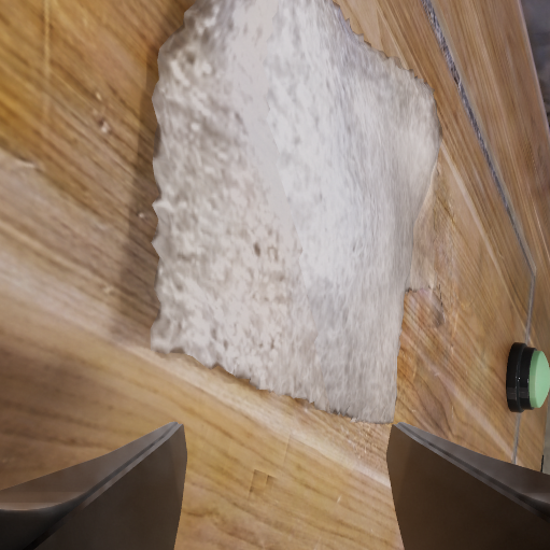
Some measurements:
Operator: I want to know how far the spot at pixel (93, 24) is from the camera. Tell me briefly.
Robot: Maybe 217 millimeters.
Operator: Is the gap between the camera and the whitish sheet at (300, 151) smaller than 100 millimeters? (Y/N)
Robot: N
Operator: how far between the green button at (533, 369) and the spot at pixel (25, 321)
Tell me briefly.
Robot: Just about 688 millimeters.
